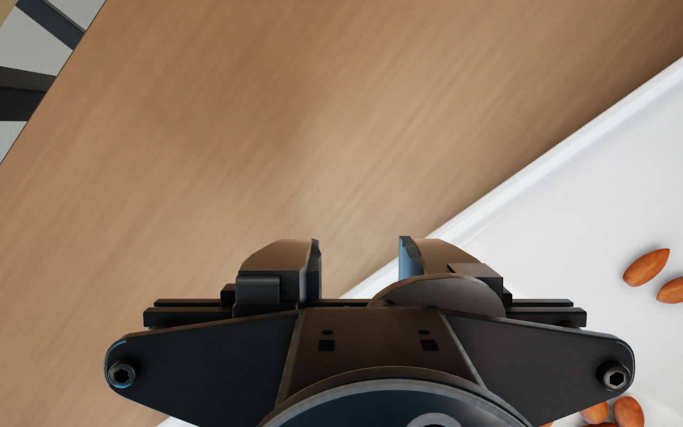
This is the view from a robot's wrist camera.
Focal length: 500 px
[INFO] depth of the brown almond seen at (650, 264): 0.221 metres.
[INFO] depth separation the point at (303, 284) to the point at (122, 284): 0.113 metres.
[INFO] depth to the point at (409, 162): 0.222 metres.
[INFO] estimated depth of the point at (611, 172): 0.221 metres.
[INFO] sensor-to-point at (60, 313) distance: 0.233 metres.
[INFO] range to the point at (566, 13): 0.212 metres.
